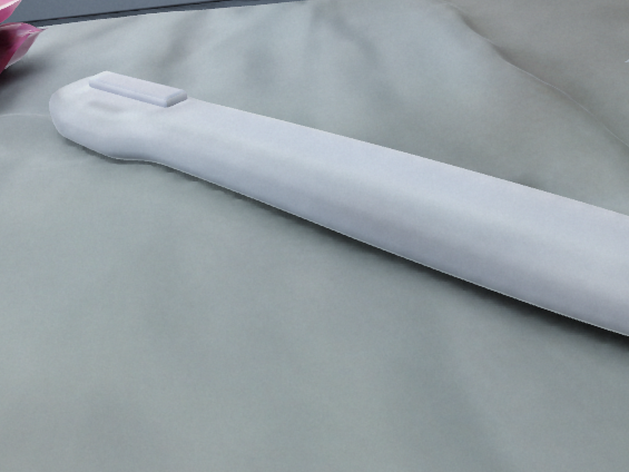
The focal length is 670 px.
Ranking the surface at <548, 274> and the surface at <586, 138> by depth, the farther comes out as the surface at <586, 138>.
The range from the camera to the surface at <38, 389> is 7.3cm.
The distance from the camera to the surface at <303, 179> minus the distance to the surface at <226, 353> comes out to 2.1cm.
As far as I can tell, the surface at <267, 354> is 8.2cm from the camera.
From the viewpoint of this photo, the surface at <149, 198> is 11.9cm away.
